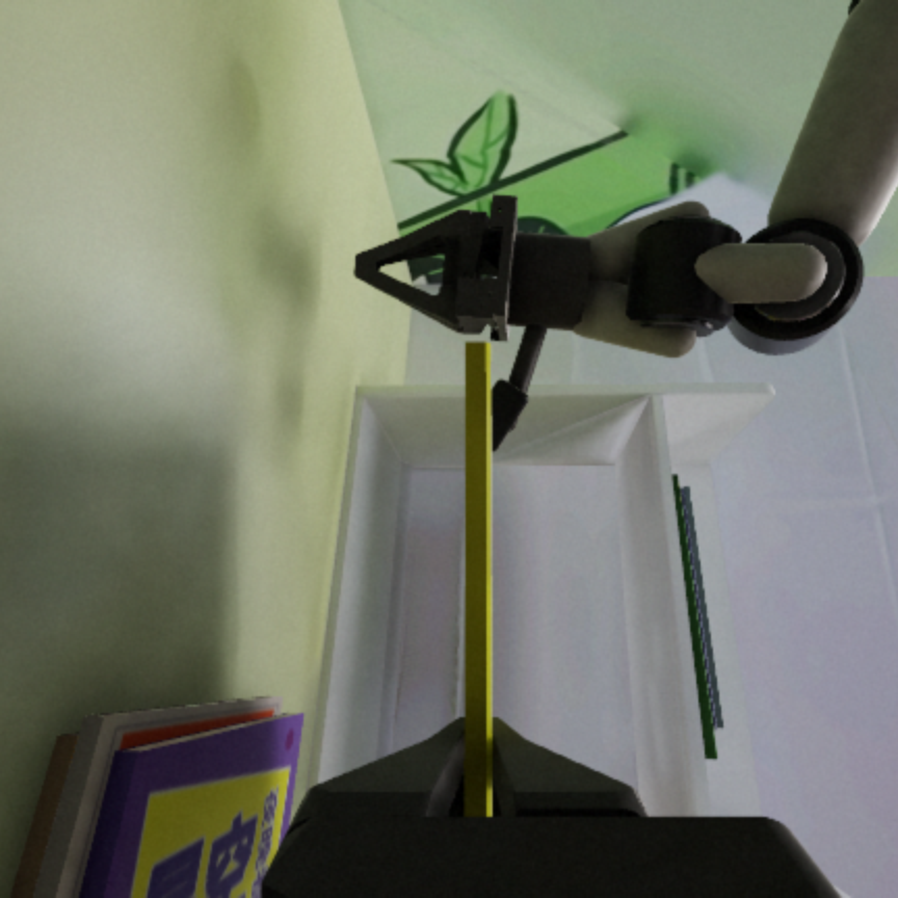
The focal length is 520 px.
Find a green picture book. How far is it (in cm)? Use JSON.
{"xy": [714, 753], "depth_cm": 36.9}
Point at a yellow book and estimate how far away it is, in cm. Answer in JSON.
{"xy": [477, 398], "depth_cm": 11.9}
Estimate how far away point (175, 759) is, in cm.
18.9
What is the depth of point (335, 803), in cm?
7.4
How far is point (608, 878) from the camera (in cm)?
6.5
